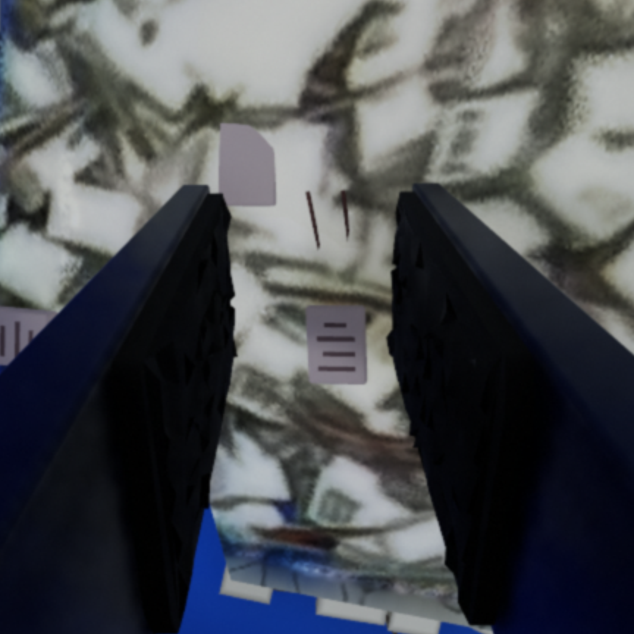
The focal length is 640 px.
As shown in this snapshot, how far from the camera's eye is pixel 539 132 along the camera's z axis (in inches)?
4.10

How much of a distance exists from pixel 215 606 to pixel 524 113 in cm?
11.5

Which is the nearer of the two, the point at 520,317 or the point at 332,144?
the point at 520,317

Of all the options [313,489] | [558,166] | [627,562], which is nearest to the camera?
[627,562]

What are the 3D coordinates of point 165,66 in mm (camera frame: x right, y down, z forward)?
(-26, -43, 112)

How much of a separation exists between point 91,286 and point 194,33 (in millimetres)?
74

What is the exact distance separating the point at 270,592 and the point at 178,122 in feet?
0.308

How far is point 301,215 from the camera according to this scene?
0.364ft

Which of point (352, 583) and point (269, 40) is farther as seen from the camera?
point (352, 583)

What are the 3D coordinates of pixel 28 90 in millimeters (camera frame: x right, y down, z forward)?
(-53, -41, 118)

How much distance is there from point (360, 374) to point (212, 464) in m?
0.048

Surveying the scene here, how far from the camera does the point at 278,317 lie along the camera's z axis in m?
0.115

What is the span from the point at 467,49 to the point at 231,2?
0.132 feet

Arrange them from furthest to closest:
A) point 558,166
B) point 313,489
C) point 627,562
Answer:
1. point 313,489
2. point 558,166
3. point 627,562

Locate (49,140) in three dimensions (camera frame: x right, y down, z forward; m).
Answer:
(-0.049, -0.032, 0.119)

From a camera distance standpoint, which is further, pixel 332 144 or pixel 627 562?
pixel 332 144

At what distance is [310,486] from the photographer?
4.96 inches

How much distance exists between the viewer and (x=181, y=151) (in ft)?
0.372

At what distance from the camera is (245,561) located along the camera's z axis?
13.1 centimetres

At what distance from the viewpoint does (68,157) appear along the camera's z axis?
11.9 cm

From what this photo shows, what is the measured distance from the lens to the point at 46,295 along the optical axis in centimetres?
12.6

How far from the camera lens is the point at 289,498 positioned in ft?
0.418

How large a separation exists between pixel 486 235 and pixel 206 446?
0.036 m
